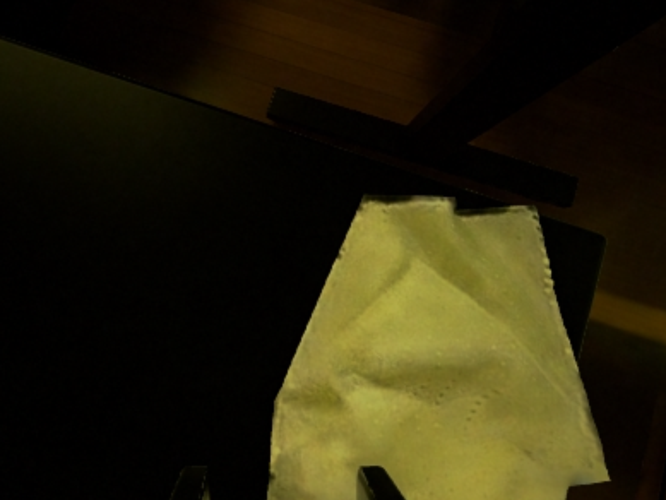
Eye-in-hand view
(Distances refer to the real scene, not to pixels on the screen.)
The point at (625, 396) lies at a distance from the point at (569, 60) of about 734 millimetres.
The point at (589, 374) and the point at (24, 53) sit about 1030 millimetres from each other.
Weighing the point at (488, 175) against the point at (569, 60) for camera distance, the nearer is the point at (569, 60).
